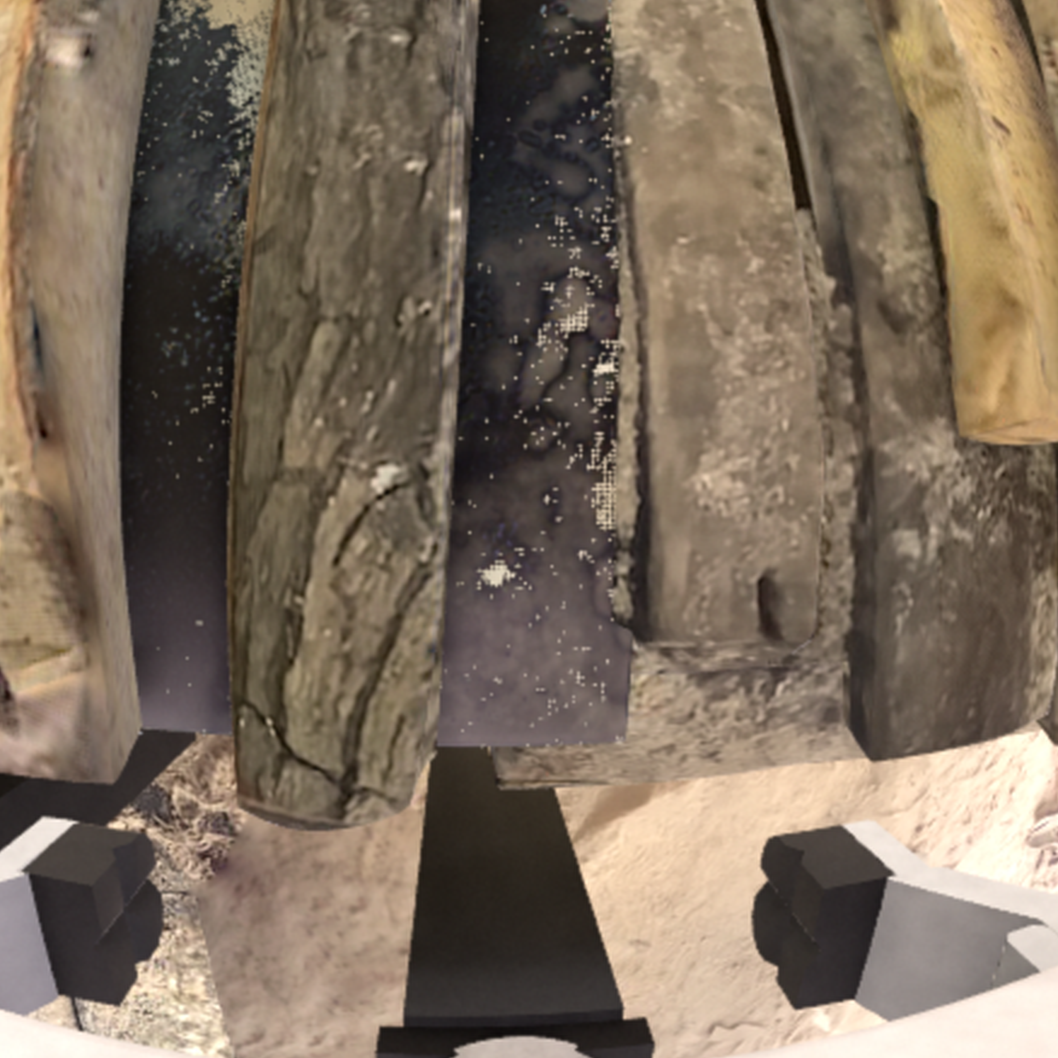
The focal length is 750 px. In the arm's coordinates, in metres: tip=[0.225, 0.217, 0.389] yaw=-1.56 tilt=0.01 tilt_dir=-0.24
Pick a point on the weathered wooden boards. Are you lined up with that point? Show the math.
Weathered wooden boards: pixel (679, 443)
Going straight down, the gripper lands at: (457, 588)
Error right in the picture ≈ 0.115 m
Error up in the picture ≈ 0.075 m
Picture right, in the arm's axes = (cos(yaw), sin(yaw)) = (cos(-1.56), sin(-1.56)) = (0.011, -1.000)
Picture up, in the arm's axes = (-sin(yaw), cos(yaw)) = (1.000, 0.011)
Move = error right * picture right + error up * picture up = 0.115 * (0.011, -1.000) + 0.075 * (1.000, 0.011) = (0.076, -0.114) m
Goal = tip + move = (0.225, 0.217) + (0.076, -0.114) = (0.301, 0.103) m
Length of the move = sqrt(0.076^2 + (-0.114)^2) = 0.137 m
Lined up (within 0.02 m)? 0.137 >= 0.02, so no
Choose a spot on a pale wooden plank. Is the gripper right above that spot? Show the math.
Pale wooden plank: pixel (61, 675)
Going straight down, the gripper lands at: (457, 588)
Error right in the picture ≈ -0.161 m
Error up in the picture ≈ -0.023 m
Picture right, in the arm's axes = (cos(yaw), sin(yaw)) = (cos(-1.56), sin(-1.56)) = (0.011, -1.000)
Picture up, in the arm's axes = (-sin(yaw), cos(yaw)) = (1.000, 0.011)
Move = error right * picture right + error up * picture up = -0.161 * (0.011, -1.000) + (-0.023) * (1.000, 0.011) = (-0.025, 0.161) m
Goal = tip + move = (0.225, 0.217) + (-0.025, 0.161) = (0.200, 0.378) m
Length of the move = sqrt((-0.025)^2 + 0.161^2) = 0.163 m
Lined up (within 0.02 m)? 0.163 >= 0.02, so no
